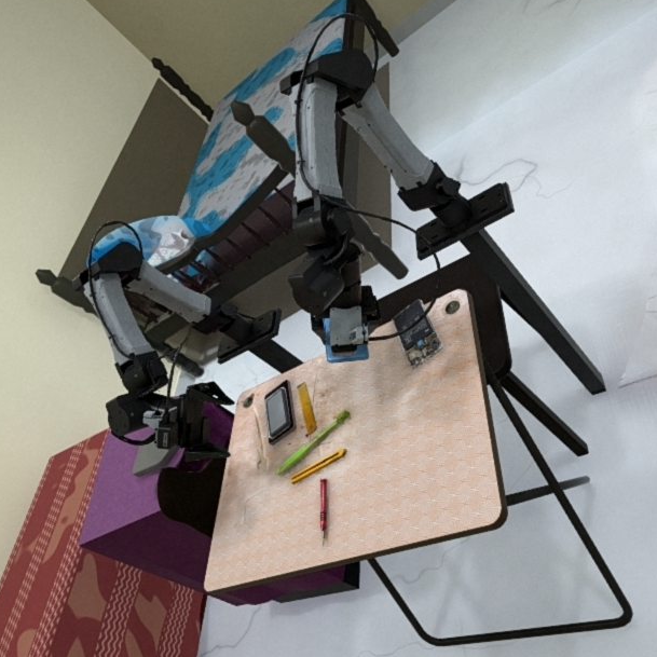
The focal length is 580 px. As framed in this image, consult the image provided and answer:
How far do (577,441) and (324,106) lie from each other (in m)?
1.060

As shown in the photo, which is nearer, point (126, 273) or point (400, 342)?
point (400, 342)

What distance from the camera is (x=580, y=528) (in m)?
1.161

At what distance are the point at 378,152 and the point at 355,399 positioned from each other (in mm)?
456

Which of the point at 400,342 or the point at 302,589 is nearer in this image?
the point at 400,342

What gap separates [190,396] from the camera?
106.3 centimetres

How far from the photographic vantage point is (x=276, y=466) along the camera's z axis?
1157mm

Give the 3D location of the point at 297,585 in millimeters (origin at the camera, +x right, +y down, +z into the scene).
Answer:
(-88, 726, 1632)

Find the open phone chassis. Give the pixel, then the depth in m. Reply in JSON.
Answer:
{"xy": [424, 346], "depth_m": 1.053}

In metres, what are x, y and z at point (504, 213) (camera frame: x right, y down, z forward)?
(0.331, -0.217, 1.088)

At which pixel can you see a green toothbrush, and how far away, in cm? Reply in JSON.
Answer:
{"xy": [339, 420], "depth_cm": 109.1}

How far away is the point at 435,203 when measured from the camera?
1060 mm

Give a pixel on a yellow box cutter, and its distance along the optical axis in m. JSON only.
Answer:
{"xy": [323, 463], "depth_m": 1.061}

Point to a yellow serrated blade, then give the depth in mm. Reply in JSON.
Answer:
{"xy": [306, 412], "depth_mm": 1182}

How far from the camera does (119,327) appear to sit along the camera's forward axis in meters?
1.140

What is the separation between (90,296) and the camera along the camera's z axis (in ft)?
3.776

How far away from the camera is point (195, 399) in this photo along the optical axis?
109.4 centimetres

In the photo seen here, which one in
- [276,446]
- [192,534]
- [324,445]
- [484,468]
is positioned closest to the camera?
[484,468]

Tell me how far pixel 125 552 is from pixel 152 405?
60.4cm

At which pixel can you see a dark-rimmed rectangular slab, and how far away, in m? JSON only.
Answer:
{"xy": [289, 395], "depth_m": 1.241}

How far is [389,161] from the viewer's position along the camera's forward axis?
101.8 cm

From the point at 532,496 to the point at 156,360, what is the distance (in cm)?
76.2
